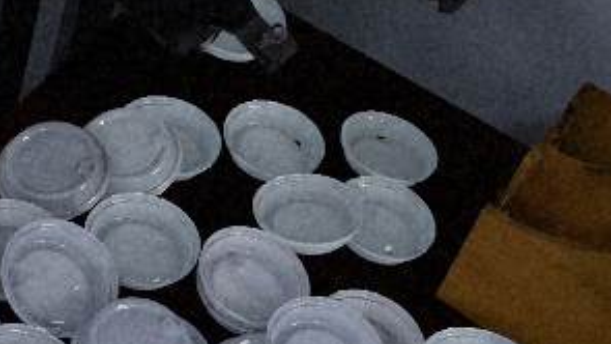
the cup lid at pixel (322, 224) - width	9.0 cm
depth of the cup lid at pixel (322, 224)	109.1 cm
